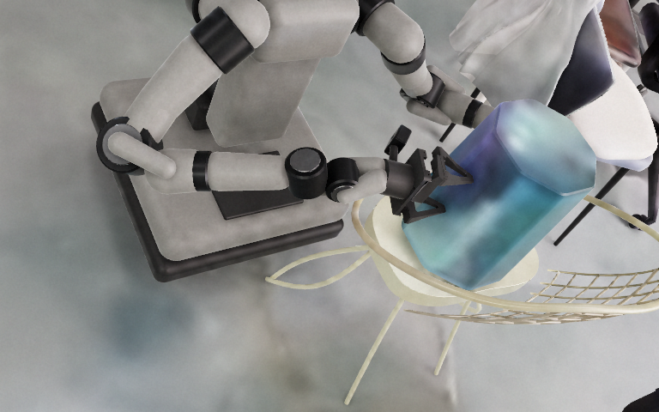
[request] From where this photo was taken, how far away is the blue grey chair near (596, 77)?
A) 1.41 metres
B) 0.66 metres
C) 3.00 metres
D) 6.38 metres
[reply] A)
[request] Tell me how far into the scene the yellow wire chair near (412, 272) sits, measured from the camera.
A) 3.87 metres
B) 1.95 metres
C) 7.66 metres
D) 0.99 metres
[reply] D)
[request] What is the depth value of the point at (338, 172)?
A) 1.04 metres
B) 0.60 metres
[reply] A)
[request] Straight-line distance, the point at (510, 192) to the point at (593, 372)?
A) 4.24 metres
B) 1.03 metres
C) 2.09 metres
D) 0.51 metres
[reply] B)
[request] For the point at (593, 372) and the teal waste bin near (509, 194), how much farther from the camera is the first?
A) 5.43 metres
B) 2.86 metres
C) 1.51 metres
D) 0.79 metres
[reply] D)
[request] What's the front-to-back distance from the point at (510, 192) to the point at (87, 1), relative to the camera?
A) 1.63 metres
B) 0.89 metres
C) 3.01 metres
[reply] B)
[request] Please report the distance between the lens and the point at (468, 24).
A) 3.34 metres
B) 1.08 metres
C) 1.58 metres
D) 2.29 metres
[reply] C)
[request] How far is the point at (402, 151) from where the picture was taken?
A) 2.06 metres
B) 6.69 metres
C) 4.52 metres
D) 3.05 metres
[reply] A)
